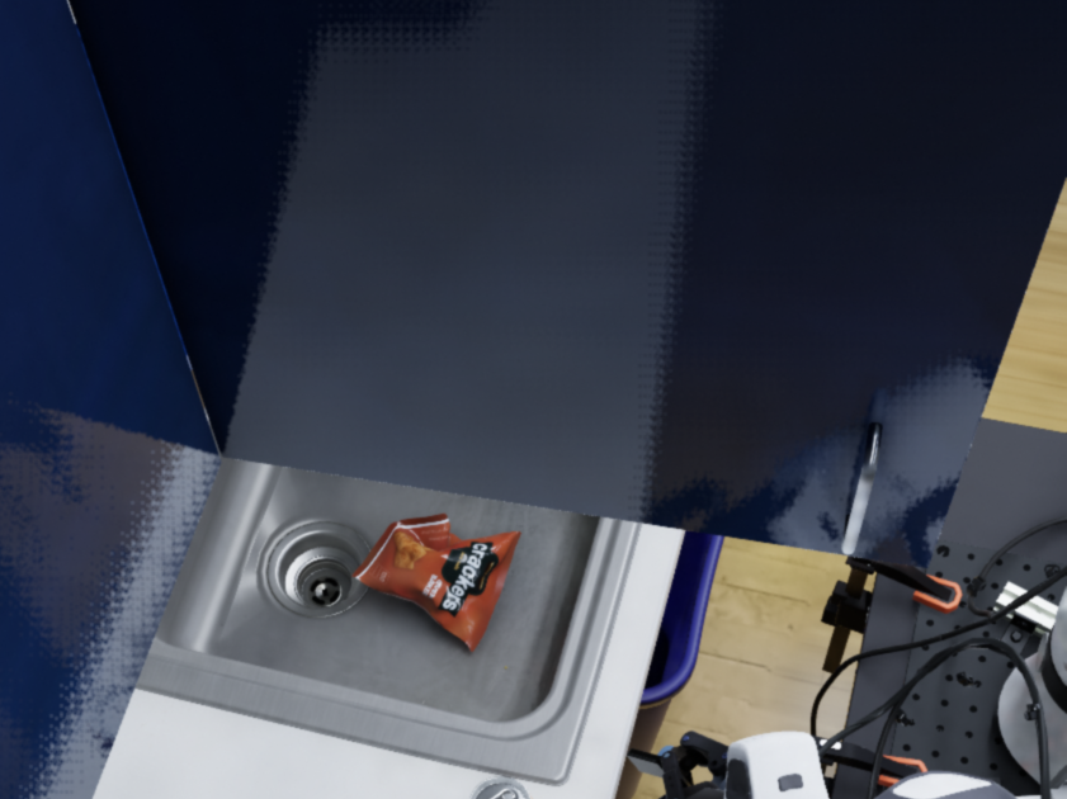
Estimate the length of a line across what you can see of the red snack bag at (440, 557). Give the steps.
Actual size ≈ 13.4 cm
Edge pixels: (389, 525), (499, 594)
Apparent size = √((499 − 389)² + (594 − 525)²) = 130 px
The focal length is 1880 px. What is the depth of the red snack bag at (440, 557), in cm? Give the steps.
Depth = focal length × actual size / apparent size = 1880 × 13.4 / 130 = 193.8 cm
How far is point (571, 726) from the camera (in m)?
1.739
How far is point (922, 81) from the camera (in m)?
0.790
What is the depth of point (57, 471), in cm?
96.9
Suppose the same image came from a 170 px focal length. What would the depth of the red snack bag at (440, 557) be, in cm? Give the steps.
Depth = focal length × actual size / apparent size = 170 × 13.4 / 130 = 17.5 cm
